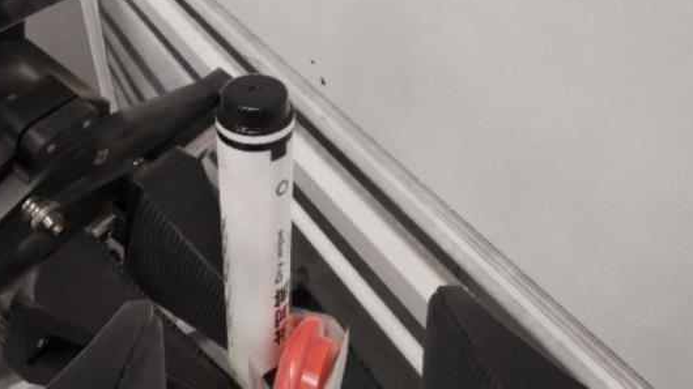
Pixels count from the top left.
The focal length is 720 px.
Tell me the horizontal and vertical moves to align the end effector with the white marker located at x=262, y=175. Use millimeters. 6 millimeters to the left and 20 millimeters up, then it's aligned.
Give the end-effector-frame move to pixel x=277, y=244, all three parts. Use millimeters. Pixel x=277, y=244 is 3 millimeters to the left, 1 millimeter up and 30 millimeters forward.
What about pixel x=558, y=82, within 70 millimeters of the jaw tips? (yes/no) no
How much further along its pointing direction must the tool tip go to reach the level of the white marker located at x=262, y=175? Use millimeters. It's 23 millimeters.
